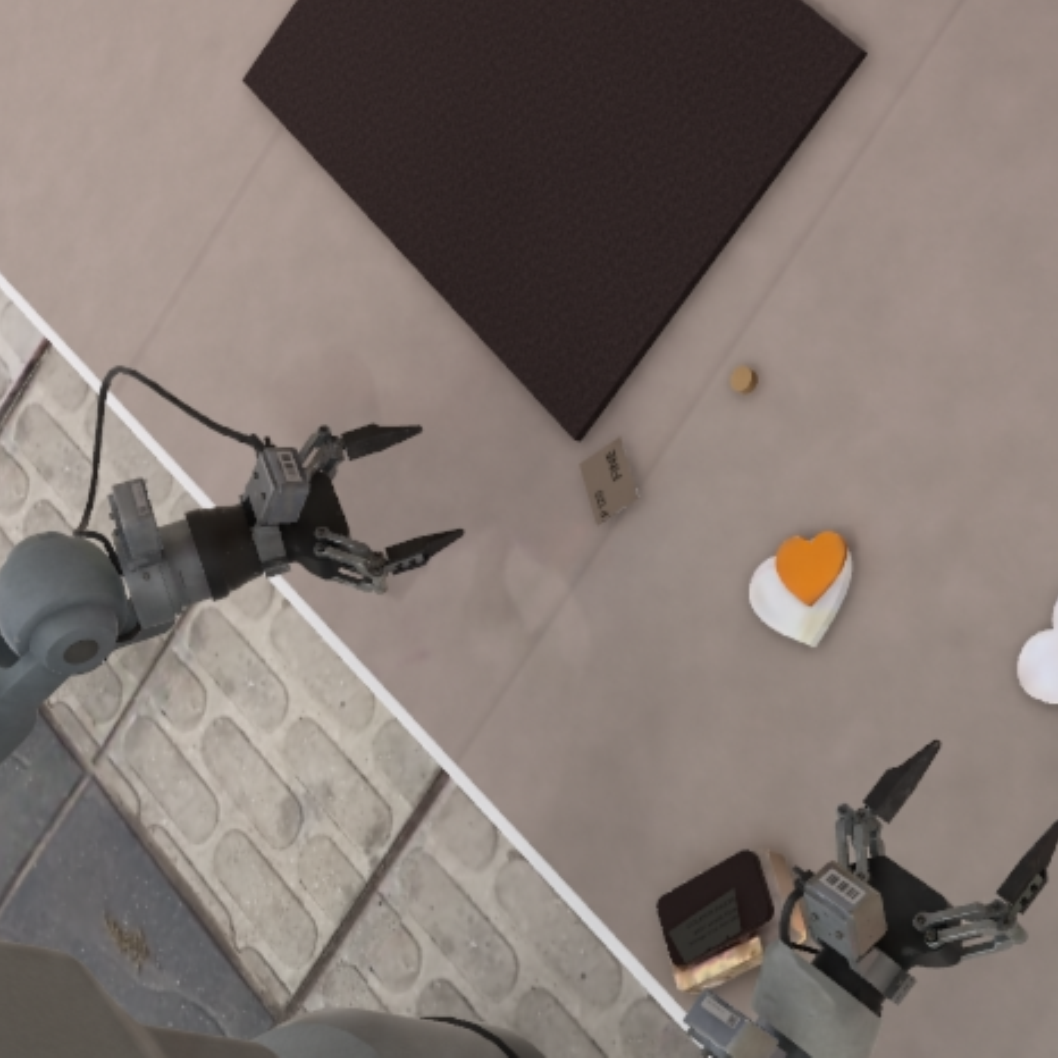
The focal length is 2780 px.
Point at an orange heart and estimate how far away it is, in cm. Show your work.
Pixel: (818, 571)
Edges: (785, 586), (837, 534)
Apparent span = sqrt((837 - 785)^2 + (586 - 534)^2) = 74 px
Actual span: about 5.5 cm
Depth = focal length * actual span / apparent span = 2780 * 5.5 / 74 = 206.6 cm
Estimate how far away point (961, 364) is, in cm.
200.7
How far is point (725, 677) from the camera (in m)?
2.065
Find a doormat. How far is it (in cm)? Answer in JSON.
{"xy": [539, 185], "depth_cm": 230.6}
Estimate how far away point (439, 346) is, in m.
2.340
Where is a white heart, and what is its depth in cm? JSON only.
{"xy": [791, 611], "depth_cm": 203.2}
